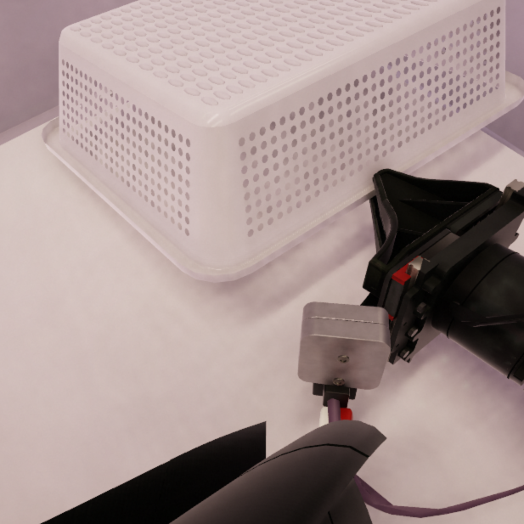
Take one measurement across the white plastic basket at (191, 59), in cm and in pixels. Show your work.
Actual size ≈ 35.2 cm
Edges: (43, 140), (462, 140)
Apparent size = 462 − 43 = 419 px
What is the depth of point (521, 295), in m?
0.24
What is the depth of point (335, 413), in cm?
25.4
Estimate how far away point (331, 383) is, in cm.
25.5
